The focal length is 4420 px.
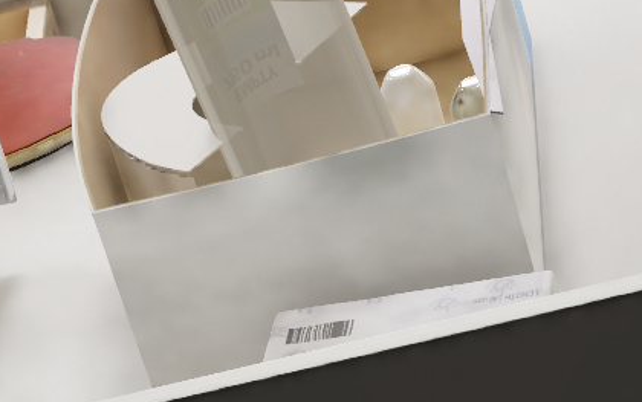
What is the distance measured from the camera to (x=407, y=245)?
7.276 ft

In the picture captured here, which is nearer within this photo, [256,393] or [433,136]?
[256,393]

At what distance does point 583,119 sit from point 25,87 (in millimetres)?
373

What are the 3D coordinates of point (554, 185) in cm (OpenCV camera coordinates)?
(12.5, -0.8, 236.1)

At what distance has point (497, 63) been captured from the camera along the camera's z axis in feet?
7.442

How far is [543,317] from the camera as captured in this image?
76.99 inches

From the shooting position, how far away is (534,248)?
2.249 meters

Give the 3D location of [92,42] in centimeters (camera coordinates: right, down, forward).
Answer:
(-12.4, -8.6, 239.5)

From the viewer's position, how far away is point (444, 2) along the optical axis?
249.9 centimetres

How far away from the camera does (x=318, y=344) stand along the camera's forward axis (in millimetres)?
2151

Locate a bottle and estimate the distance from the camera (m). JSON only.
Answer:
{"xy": [282, 6], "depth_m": 2.201}

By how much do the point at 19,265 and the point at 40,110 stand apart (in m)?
0.158

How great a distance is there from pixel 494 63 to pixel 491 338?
11.64 inches

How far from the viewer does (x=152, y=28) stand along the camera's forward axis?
8.190ft

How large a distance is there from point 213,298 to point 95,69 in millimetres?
203

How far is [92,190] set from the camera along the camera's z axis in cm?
225.6

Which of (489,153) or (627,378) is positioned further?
(489,153)
